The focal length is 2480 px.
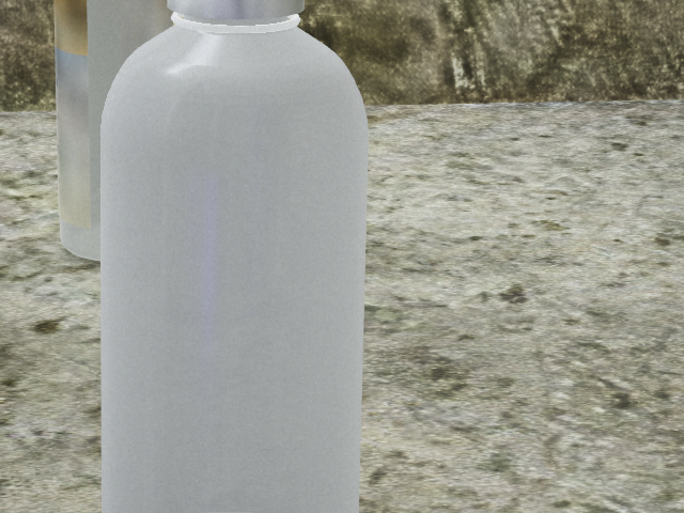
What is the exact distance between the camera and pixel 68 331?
751 mm

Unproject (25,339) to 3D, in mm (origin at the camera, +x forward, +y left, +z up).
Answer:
(744, 95, -25)

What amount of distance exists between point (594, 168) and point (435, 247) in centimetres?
12.6

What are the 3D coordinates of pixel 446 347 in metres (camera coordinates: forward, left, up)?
(0.745, -0.031, -0.027)

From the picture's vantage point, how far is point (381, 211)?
88.5 cm

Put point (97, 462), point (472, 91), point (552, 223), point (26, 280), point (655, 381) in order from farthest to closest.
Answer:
point (472, 91)
point (552, 223)
point (26, 280)
point (655, 381)
point (97, 462)

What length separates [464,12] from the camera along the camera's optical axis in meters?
1.031

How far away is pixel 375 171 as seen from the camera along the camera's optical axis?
93.6 cm

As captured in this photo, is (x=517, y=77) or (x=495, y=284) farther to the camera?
(x=517, y=77)

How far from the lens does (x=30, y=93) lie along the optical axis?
3.316ft

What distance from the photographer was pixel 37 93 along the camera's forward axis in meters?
1.011

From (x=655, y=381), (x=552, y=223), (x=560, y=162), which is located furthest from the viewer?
(x=560, y=162)

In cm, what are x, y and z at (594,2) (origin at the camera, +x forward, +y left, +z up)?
(104.0, -10.6, 10.6)

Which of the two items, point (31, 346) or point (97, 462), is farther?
point (31, 346)

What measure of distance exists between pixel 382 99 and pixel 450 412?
1.183ft

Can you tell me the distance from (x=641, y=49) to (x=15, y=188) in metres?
0.293

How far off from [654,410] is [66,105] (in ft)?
0.746

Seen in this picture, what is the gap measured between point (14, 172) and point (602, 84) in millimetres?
268

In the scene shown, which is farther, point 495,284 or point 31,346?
point 495,284

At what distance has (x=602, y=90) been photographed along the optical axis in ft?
3.450

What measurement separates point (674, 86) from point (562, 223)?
202 mm

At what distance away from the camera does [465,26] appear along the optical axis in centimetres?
103.3

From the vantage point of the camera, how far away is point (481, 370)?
28.61 inches
